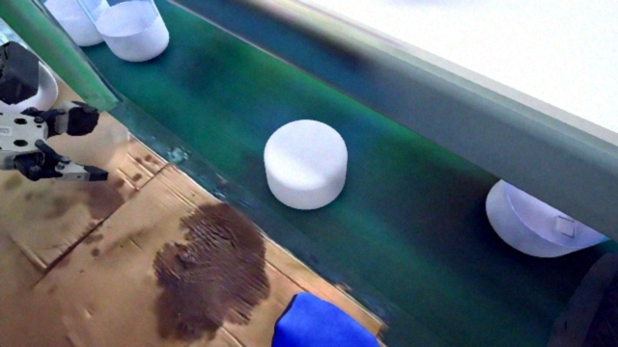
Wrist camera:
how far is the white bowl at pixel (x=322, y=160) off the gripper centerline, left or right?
3.2 cm to the right
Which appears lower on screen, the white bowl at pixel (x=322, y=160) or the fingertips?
the fingertips
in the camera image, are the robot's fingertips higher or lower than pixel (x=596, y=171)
lower
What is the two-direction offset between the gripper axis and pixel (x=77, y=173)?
30.4 cm to the left / 7.7 cm down
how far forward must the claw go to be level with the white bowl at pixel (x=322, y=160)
41.4 cm
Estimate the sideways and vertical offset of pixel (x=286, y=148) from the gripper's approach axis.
3.2 cm to the left / 7.8 cm down
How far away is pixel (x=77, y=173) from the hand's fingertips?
43.5 cm
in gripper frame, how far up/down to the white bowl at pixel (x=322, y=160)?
9.3 cm down
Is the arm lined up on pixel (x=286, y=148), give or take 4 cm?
no
